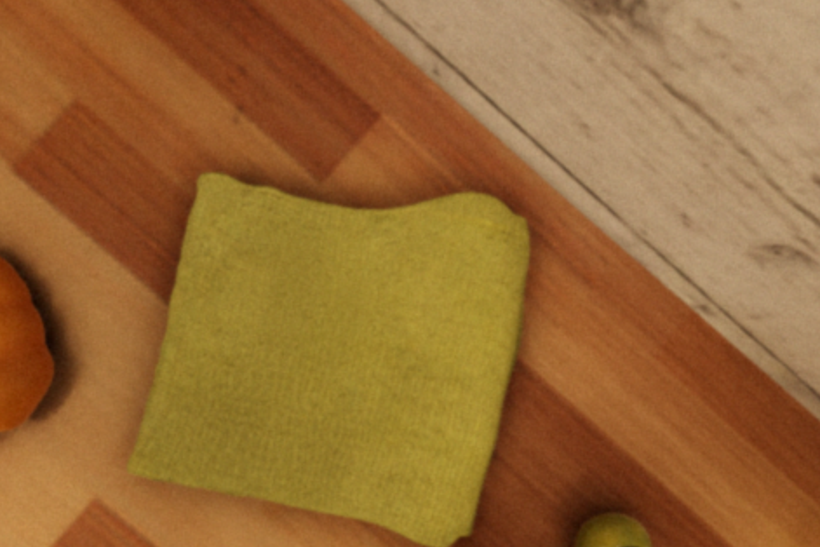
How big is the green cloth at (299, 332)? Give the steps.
Physical size: about 10.3 cm
Edges: (170, 301), (508, 382)
Size in pixels = sqrt((508 - 170)^2 + (382 - 301)^2) = 348 px
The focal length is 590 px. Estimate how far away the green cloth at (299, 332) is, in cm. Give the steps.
Distance = focal length * physical size / size in pixels = 590 * 10.3 / 348 = 17.5 cm
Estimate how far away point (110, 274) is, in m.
0.18
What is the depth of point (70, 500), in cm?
17.9
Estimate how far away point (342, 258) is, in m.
0.17
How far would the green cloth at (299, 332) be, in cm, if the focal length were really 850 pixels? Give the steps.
Distance = focal length * physical size / size in pixels = 850 * 10.3 / 348 = 25.2 cm
